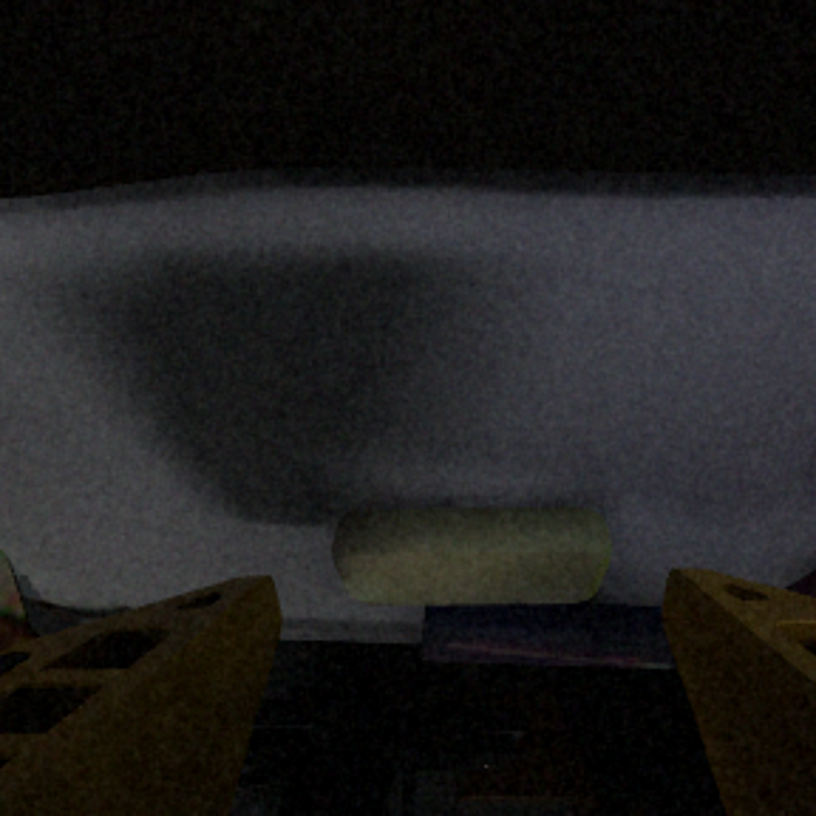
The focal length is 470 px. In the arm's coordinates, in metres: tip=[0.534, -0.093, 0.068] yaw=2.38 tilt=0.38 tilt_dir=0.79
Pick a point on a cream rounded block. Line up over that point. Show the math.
Cream rounded block: pixel (398, 568)
Where the gripper would land: (465, 560)
Offset right in the image ≈ -0.014 m
Offset up in the image ≈ -0.002 m
Image right, in the arm's axes = (cos(yaw), sin(yaw)) = (cos(2.38), sin(2.38)) = (-0.724, 0.690)
Image up, in the arm's axes = (-sin(yaw), cos(yaw)) = (-0.690, -0.724)
Move = offset right × image right + offset up × image up = -0.014 × (-0.724, 0.690) + (-0.002) × (-0.690, -0.724) = (0.012, -0.008) m
New position = tip + move = (0.534, -0.093) + (0.012, -0.008) = (0.546, -0.101) m
Length of the move = √(0.012² + (-0.008)²) = 0.014 m
Lined up already (within 0.02 m)? 0.014 < 0.02, so yes
